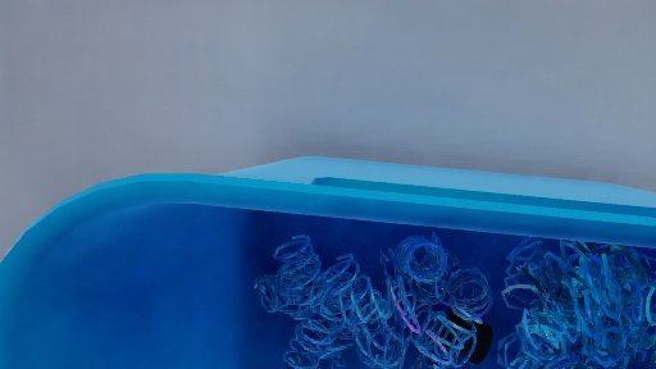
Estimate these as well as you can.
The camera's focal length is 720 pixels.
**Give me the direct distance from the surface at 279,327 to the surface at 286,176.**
approx. 6.6 cm

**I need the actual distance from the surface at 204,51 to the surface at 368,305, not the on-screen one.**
approx. 5.4 cm

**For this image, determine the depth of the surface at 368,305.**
approx. 12.5 cm

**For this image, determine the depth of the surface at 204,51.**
approx. 13.0 cm

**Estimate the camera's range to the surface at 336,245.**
approx. 13.9 cm

